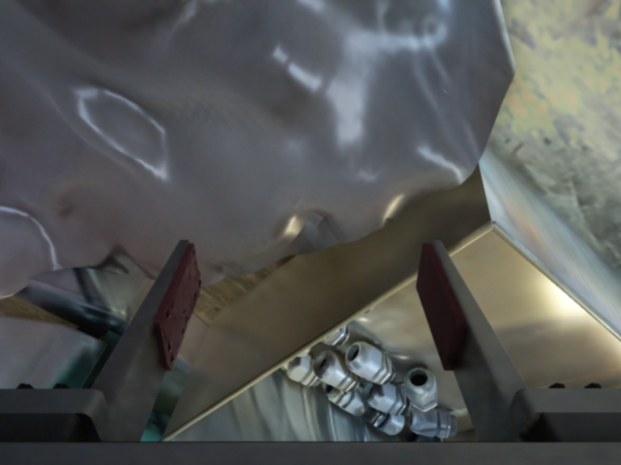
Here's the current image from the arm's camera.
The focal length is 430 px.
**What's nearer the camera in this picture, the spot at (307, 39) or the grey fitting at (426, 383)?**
spot at (307, 39)

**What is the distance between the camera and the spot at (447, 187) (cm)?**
20.9

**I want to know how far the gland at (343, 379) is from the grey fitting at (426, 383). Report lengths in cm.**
7.9

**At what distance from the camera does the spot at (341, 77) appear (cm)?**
22.0

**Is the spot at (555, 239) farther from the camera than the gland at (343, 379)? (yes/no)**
no

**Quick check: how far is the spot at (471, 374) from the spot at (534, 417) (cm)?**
3.0

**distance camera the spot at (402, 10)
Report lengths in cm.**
20.4

